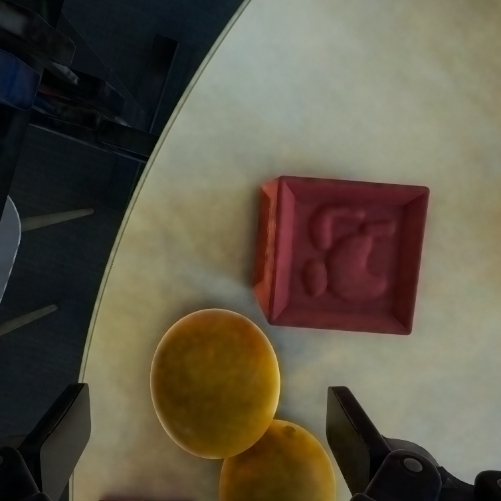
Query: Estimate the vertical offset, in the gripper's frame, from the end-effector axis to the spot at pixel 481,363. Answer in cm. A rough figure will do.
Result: In the gripper frame, the vertical correction needed to align with the spot at pixel 481,363 is 1 cm down.
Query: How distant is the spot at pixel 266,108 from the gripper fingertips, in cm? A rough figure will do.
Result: About 13 cm from the spot at pixel 266,108.
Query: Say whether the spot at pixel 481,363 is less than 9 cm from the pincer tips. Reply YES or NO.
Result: NO
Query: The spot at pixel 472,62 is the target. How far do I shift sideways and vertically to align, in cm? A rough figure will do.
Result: Shift 13 cm to the right and 14 cm up.
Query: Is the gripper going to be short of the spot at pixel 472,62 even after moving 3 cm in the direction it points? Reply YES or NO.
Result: YES
